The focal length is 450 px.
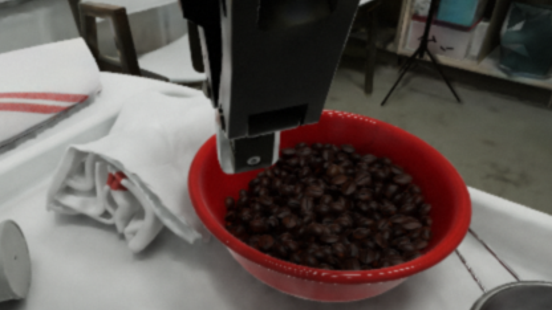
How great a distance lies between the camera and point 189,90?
418 millimetres

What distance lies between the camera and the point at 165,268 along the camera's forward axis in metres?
0.276

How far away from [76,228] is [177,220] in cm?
8.5

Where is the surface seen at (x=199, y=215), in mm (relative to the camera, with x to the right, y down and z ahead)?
(-41, 32, 236)

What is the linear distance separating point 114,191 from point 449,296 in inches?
8.28

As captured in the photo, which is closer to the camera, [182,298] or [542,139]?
[182,298]

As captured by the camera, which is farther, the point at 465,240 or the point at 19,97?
the point at 19,97

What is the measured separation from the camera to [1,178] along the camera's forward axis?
0.307 meters

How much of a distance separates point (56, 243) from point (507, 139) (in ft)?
5.993

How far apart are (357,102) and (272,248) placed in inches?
71.17

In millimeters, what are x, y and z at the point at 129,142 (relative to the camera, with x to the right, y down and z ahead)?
(-94, -8, 278)

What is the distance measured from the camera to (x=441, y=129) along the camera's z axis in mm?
1849

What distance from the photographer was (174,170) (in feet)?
0.960

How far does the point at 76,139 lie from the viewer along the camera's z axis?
1.155ft

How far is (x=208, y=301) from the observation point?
258 millimetres

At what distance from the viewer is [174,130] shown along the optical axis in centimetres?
31.1

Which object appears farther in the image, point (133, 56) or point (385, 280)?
point (133, 56)
